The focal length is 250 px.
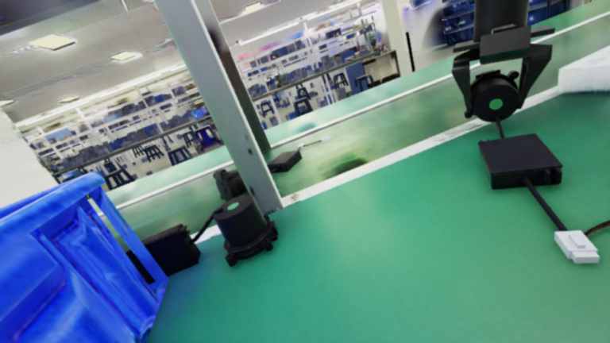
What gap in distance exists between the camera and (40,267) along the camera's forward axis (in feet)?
0.588

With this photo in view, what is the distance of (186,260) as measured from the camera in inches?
13.40

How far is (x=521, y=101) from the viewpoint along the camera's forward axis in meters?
0.352

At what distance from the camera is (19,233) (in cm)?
17.4

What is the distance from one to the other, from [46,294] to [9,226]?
0.058 meters

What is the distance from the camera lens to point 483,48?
0.911 feet

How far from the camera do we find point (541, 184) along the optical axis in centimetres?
25.5

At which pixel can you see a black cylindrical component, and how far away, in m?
[244, 239], 0.308 m

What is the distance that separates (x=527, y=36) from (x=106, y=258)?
1.606ft

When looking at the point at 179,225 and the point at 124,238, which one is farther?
the point at 179,225

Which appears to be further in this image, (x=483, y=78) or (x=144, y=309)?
(x=483, y=78)

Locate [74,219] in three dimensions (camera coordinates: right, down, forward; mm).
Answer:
(-221, 46, 239)

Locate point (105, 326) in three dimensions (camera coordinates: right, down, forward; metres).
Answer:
(-0.179, 0.139, 0.224)

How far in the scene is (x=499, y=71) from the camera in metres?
0.389

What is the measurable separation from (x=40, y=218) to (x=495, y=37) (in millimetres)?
456

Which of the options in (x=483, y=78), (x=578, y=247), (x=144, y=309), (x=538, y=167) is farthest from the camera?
(x=483, y=78)

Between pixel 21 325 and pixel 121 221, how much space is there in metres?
0.138

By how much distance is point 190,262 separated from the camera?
342 mm
